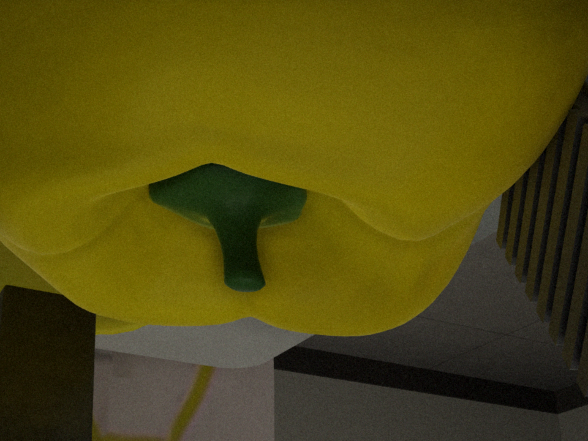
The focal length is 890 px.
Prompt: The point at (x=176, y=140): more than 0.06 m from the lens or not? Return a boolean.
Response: true

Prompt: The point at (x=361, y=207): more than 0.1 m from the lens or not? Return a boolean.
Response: false

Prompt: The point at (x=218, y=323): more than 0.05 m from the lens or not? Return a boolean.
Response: true

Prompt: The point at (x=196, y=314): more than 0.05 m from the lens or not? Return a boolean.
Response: true

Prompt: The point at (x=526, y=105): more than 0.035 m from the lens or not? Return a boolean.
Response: true

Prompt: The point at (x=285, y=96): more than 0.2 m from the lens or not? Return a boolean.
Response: false

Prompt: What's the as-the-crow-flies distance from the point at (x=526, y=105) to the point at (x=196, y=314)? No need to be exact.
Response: The distance from the point at (x=526, y=105) to the point at (x=196, y=314) is 0.05 m.

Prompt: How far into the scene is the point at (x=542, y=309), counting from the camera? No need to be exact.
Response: The depth at the point at (x=542, y=309) is 0.09 m.

